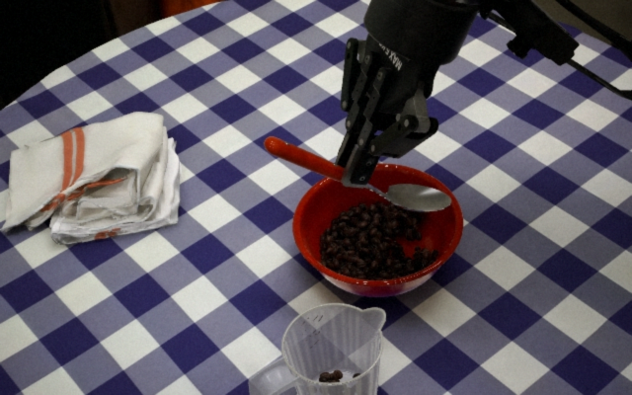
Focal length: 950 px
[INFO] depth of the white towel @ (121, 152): 100.3 centimeters
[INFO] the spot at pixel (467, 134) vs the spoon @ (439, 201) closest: The spoon @ (439, 201)
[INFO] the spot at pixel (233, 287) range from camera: 94.0 centimeters
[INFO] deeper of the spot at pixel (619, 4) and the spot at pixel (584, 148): The spot at pixel (619, 4)
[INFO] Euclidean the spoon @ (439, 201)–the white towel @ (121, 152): 36.4 centimeters
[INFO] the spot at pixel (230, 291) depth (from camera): 93.6 centimeters
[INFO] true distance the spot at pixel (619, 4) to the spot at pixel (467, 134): 161.8 centimeters
